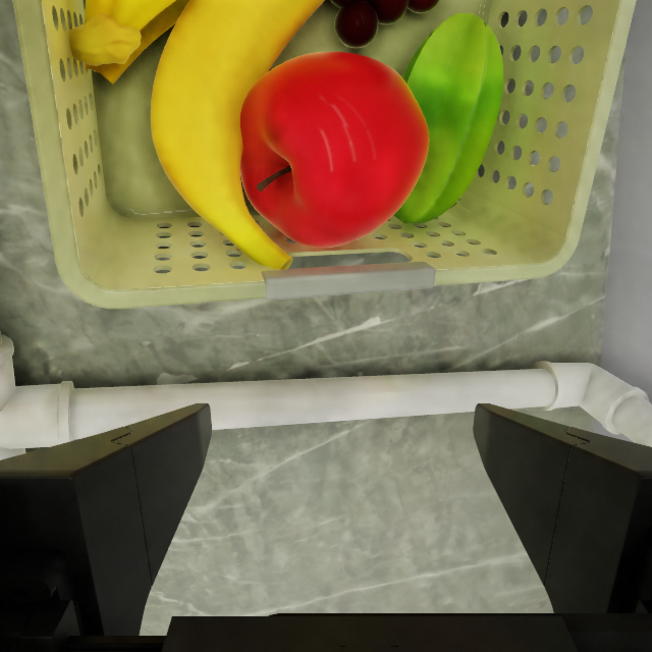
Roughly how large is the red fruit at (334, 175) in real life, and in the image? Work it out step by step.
Physical span: about 7.3 cm
Edge pixels: (334, 52), (334, 246)
Span in the image = 246 - 52 = 194 px
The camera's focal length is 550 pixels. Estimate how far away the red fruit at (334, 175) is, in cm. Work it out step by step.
Distance from the camera = focal length * physical span / span in the image = 550 * 7.3 / 194 = 20.7 cm
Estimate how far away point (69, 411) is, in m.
0.26
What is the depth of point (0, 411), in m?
0.25
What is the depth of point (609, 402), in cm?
34.4
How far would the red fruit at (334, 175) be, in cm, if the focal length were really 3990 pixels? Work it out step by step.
Distance from the camera = focal length * physical span / span in the image = 3990 * 7.3 / 194 = 150.1 cm
